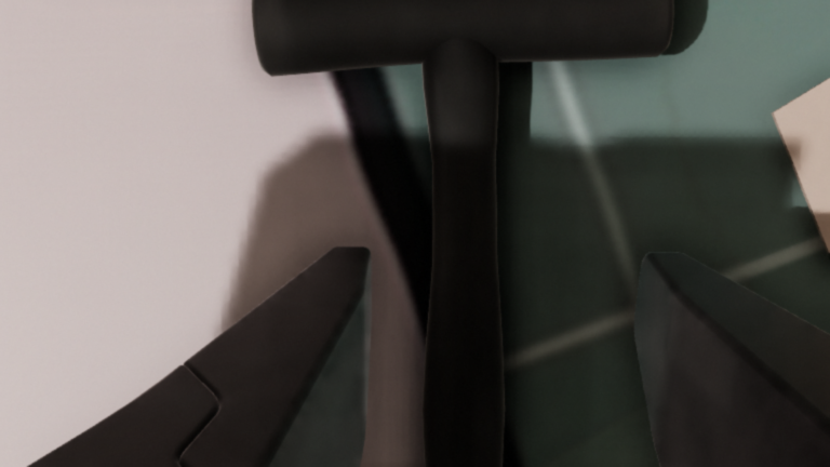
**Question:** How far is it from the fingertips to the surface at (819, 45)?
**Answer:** ~0.058 m

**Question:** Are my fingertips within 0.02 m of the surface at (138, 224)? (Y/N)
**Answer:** N

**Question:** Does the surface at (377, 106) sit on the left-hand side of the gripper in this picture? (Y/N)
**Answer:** Y

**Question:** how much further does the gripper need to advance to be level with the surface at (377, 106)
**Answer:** ~0.030 m

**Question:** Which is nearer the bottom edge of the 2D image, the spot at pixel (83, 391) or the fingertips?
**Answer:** the spot at pixel (83, 391)

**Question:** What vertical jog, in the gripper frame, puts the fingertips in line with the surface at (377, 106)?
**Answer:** 0.012 m up

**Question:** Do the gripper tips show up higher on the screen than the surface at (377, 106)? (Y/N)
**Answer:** N

